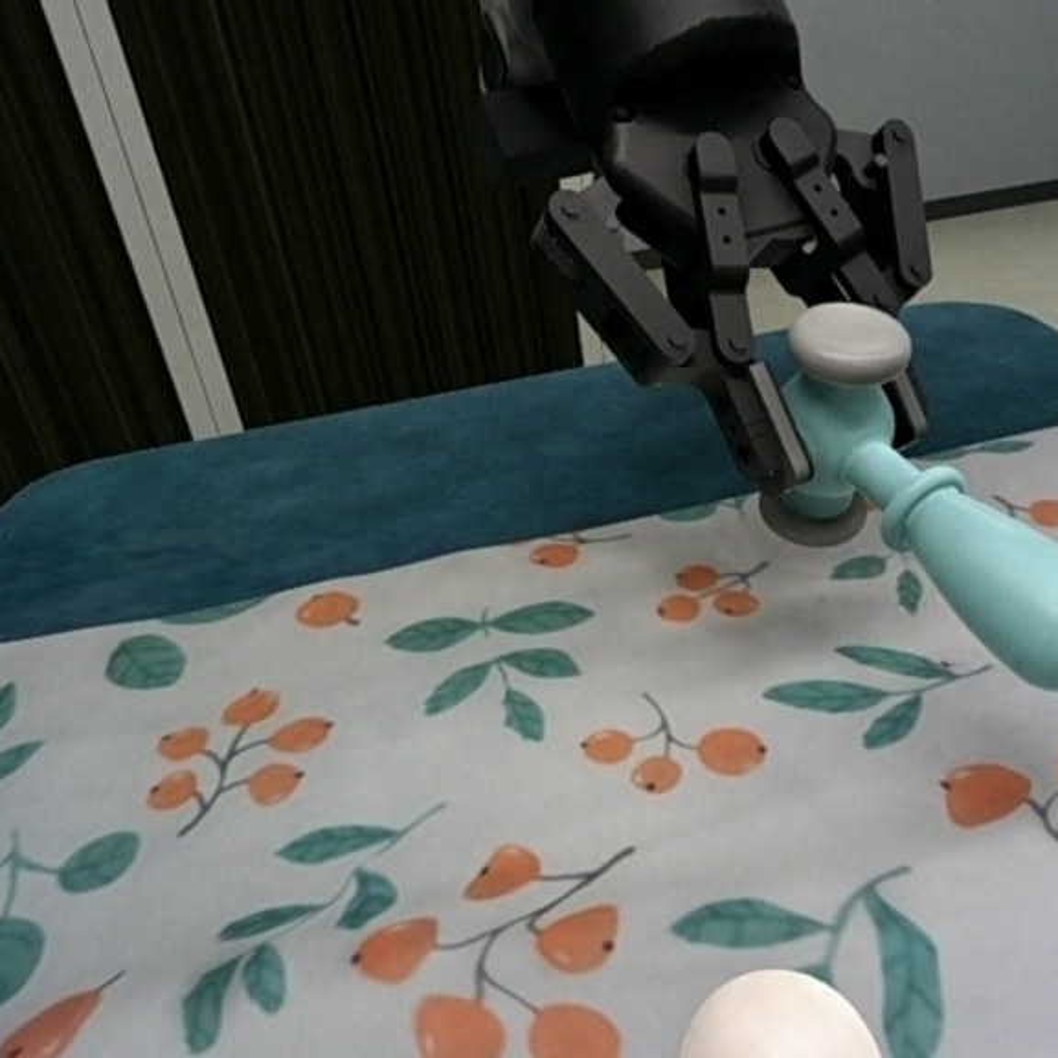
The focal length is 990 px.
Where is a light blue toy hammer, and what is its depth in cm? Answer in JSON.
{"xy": [1036, 610], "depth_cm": 23.8}
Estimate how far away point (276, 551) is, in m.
0.468
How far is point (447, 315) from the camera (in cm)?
117.5
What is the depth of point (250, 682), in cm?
37.6
